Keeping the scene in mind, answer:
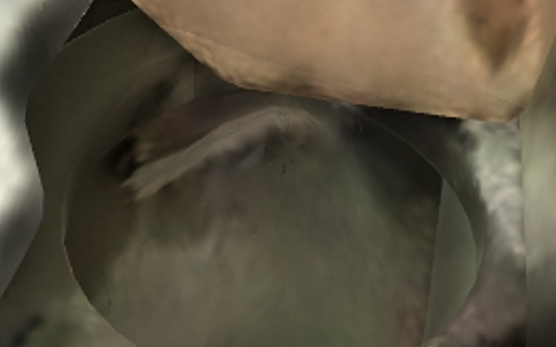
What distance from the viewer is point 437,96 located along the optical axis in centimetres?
24.2

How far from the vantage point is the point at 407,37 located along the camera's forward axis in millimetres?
237

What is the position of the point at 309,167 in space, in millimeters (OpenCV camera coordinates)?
(4, -1, 231)

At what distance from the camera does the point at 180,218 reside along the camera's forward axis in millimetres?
229

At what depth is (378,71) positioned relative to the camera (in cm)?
23.9

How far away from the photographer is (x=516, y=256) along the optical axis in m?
0.232

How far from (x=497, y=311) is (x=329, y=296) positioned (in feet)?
0.085

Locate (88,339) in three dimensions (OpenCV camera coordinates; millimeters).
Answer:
(-23, 20, 220)

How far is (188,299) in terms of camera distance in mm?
236

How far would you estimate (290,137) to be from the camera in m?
0.230

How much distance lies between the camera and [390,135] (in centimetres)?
26.8

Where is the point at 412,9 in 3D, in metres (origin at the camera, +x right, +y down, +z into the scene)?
(0.017, -0.021, 0.236)

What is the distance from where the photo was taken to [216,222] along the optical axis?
228 mm

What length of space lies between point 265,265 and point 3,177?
0.036 meters

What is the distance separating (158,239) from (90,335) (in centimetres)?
1.8
